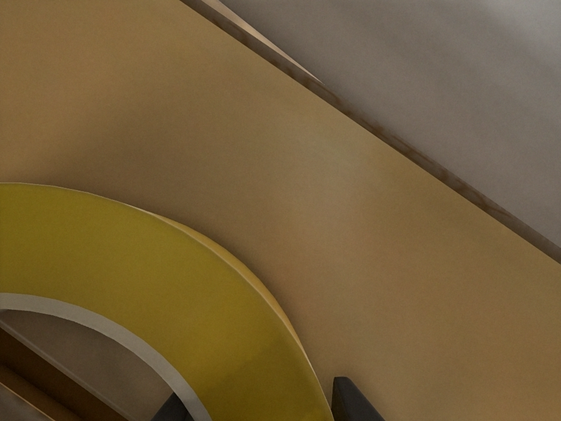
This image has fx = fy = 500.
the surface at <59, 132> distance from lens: 13 cm
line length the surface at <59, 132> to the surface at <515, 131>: 22 cm
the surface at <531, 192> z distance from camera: 30 cm
